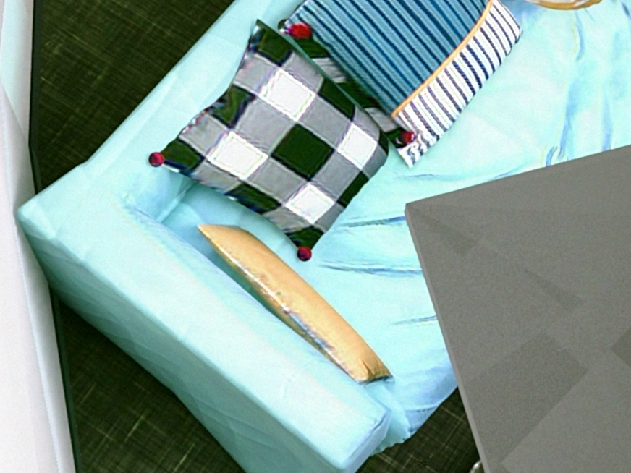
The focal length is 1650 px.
depth reading for the plain tan pillow seen at x=288, y=284 (metres)	3.56
estimated depth of the blue striped pillow seen at x=422, y=66 (metres)	3.73
the spot at x=433, y=182 camera depth (metres)	3.82
the plain tan pillow seen at x=288, y=284 distance from the blue striped pillow seen at x=422, y=66 (metres)	0.60
